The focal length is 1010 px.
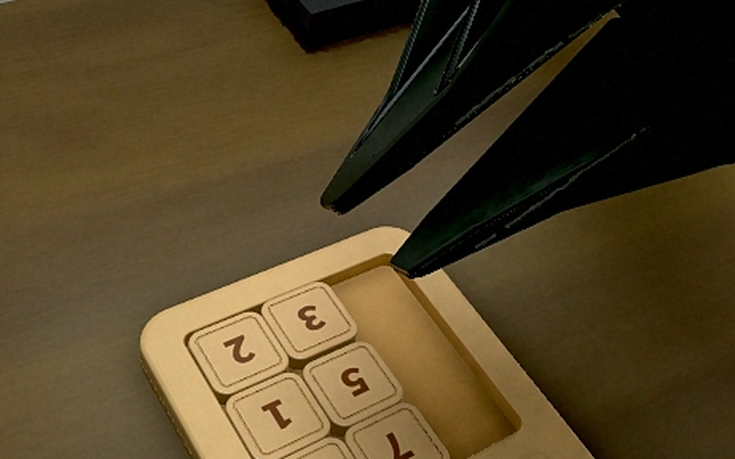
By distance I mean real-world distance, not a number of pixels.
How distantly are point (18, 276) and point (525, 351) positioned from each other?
0.617 ft

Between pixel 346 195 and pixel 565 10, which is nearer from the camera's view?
pixel 565 10

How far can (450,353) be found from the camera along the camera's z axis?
36.5 cm

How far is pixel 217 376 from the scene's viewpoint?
33.9 centimetres

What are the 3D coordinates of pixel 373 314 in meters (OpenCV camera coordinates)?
(0.002, 0.031, 0.373)

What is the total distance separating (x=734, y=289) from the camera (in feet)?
1.336

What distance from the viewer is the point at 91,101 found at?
43.9cm

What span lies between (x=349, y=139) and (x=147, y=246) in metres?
0.103

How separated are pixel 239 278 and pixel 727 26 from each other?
0.234 meters

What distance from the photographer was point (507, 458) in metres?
0.330

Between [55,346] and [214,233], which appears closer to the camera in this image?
[55,346]

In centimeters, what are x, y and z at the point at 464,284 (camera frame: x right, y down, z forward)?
(3.8, 2.1, 39.4)

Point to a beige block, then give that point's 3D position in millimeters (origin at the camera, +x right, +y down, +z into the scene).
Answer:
[281, 408], at (-28, 59, 333)

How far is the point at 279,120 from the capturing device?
444 millimetres

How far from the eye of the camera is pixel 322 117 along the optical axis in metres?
0.448

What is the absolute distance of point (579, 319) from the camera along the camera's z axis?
388 millimetres

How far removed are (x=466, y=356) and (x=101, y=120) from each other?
188 mm

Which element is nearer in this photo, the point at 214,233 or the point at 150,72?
the point at 214,233
